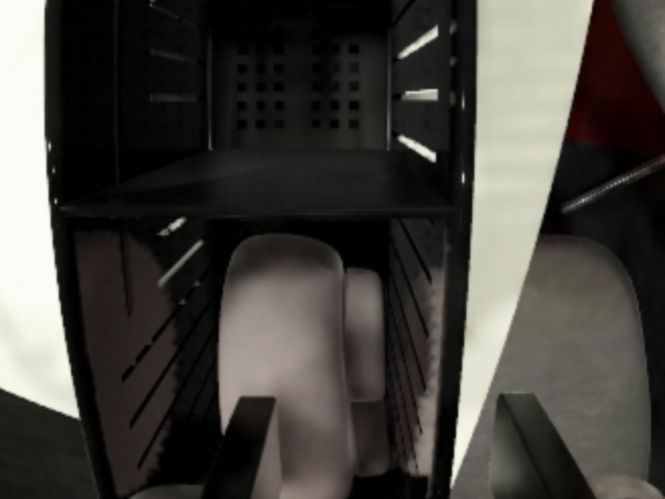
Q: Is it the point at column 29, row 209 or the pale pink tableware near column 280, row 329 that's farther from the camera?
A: Probably the point at column 29, row 209.
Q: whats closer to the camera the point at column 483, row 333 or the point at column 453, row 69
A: Closer: the point at column 453, row 69
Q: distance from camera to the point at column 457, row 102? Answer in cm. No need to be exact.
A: 7 centimetres from the camera.
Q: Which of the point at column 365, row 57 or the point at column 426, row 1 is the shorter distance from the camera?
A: The point at column 426, row 1 is nearer.
